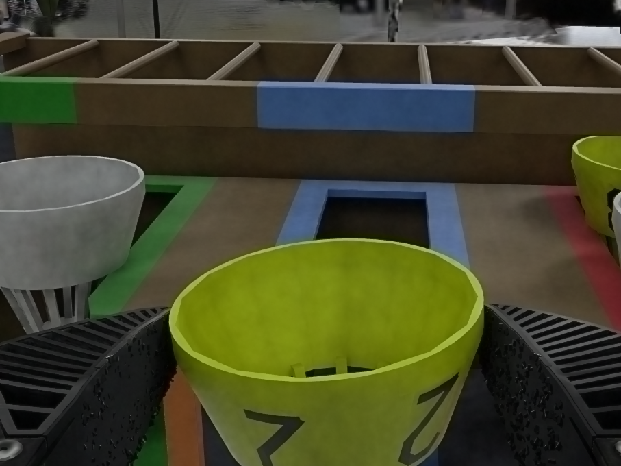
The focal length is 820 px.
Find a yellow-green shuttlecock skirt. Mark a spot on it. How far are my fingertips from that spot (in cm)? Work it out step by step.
Where the fingertips would meet: pixel (330, 311), depth ≈ 19.4 cm
Yellow-green shuttlecock skirt: pixel (280, 321), depth ≈ 20.2 cm
Forward = object depth − fingertip depth = 20.2 − 19.4 = 0.8 cm
Right of the fingertips ≈ -1.2 cm
Down from the fingertips ≈ 0.3 cm
Total distance = √(forward² + right² + down²) = √(0.8² + (-1.2)² + 0.3²) = 1.5 cm
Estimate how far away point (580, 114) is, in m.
0.22
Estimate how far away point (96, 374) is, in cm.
13.3
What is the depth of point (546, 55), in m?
0.36
